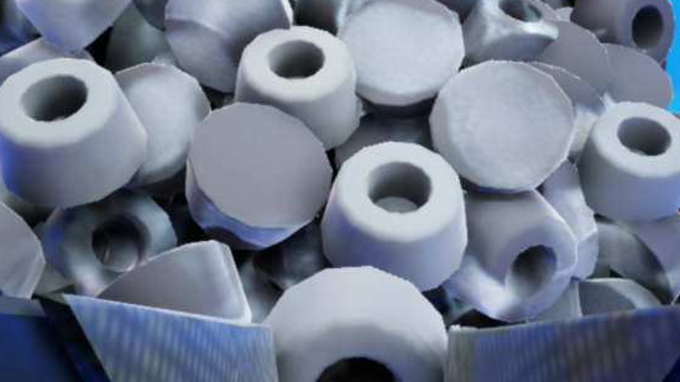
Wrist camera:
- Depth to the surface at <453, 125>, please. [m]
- 0.125 metres
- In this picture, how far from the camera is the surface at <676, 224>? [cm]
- 14.3 centimetres
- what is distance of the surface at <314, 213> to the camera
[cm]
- 11.8 centimetres
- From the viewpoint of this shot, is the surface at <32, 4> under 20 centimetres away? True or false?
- True
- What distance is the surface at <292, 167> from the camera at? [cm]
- 12.1 centimetres
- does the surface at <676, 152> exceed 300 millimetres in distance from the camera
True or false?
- False
